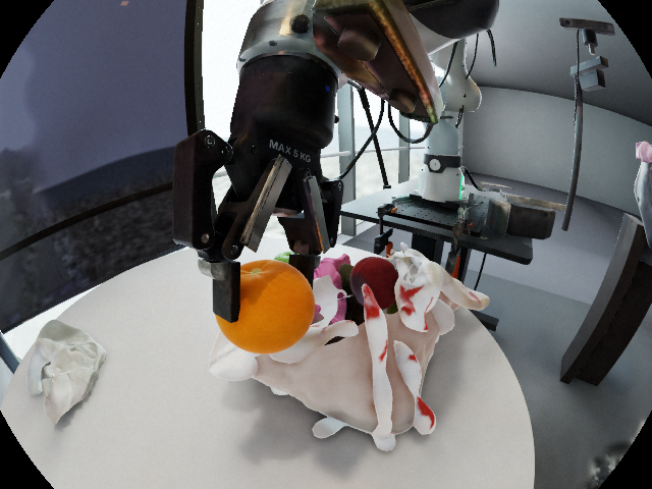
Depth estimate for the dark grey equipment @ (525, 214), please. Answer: 51.4 cm
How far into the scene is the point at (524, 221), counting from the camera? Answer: 52.2 cm
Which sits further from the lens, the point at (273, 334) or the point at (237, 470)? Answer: the point at (237, 470)
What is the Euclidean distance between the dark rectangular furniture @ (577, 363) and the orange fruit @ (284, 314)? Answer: 154.1 cm
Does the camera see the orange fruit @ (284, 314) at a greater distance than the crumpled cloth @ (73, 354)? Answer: no
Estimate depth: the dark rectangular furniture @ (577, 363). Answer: 72.1 cm
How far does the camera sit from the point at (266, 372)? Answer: 25.5 cm
